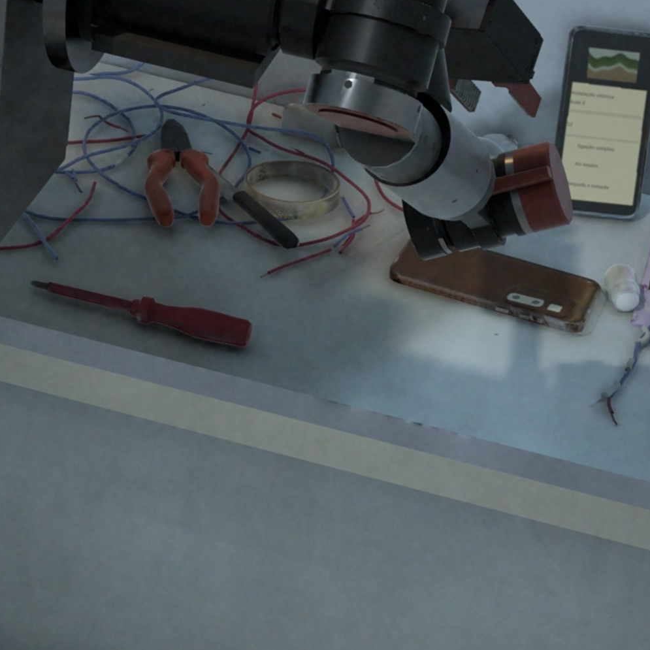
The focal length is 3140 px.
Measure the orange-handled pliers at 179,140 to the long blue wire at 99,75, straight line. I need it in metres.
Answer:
0.15
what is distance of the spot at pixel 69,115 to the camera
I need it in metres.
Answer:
2.19
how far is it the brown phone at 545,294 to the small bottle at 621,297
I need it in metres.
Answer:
0.06
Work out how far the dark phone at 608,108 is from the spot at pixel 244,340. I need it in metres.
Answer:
0.45
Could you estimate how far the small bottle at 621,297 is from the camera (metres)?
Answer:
2.63
